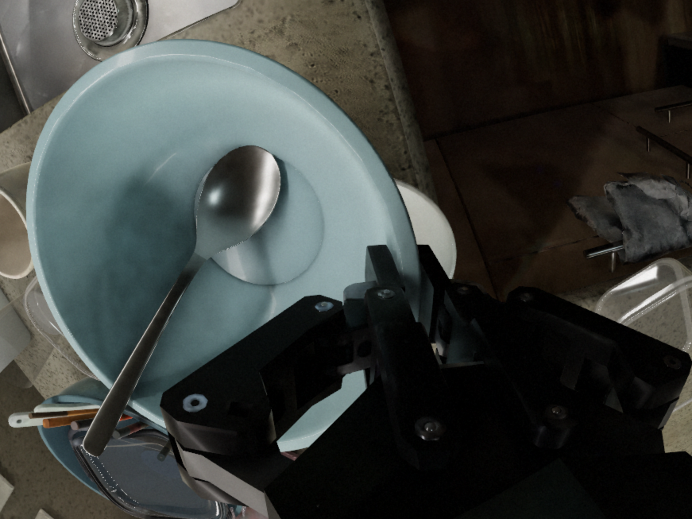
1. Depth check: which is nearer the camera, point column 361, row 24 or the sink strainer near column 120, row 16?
point column 361, row 24
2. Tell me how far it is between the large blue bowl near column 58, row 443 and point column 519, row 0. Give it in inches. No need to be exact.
52 in
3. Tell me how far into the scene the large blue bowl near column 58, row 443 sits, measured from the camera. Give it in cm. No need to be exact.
45 cm
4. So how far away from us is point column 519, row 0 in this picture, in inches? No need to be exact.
38 in
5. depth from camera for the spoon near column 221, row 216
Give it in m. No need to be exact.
0.23 m
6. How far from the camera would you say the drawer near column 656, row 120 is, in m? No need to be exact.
0.77 m
